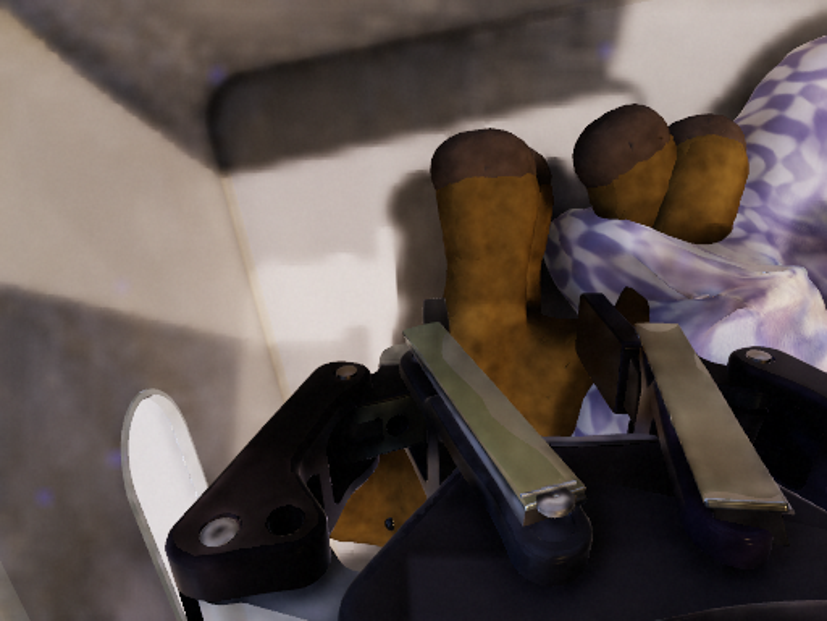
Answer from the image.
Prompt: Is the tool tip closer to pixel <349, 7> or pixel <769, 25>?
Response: pixel <349, 7>

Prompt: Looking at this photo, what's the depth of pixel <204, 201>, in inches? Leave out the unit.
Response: 7.3

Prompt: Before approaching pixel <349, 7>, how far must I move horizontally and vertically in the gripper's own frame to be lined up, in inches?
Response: left by 2.0 / up by 3.7

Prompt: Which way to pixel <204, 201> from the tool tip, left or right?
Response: left

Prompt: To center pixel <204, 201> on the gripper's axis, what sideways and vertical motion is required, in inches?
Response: left by 4.2 / up by 1.3

